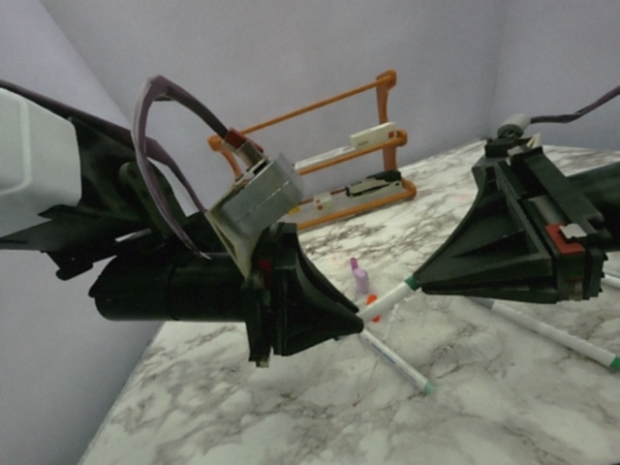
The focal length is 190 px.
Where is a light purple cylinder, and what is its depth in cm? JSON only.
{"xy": [359, 278], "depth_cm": 30.5}
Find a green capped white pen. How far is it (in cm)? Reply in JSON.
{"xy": [371, 314], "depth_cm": 18.4}
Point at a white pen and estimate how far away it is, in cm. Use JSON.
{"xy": [581, 348], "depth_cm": 19.0}
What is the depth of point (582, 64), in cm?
47.9
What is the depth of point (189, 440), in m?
0.231
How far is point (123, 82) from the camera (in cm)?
54.9
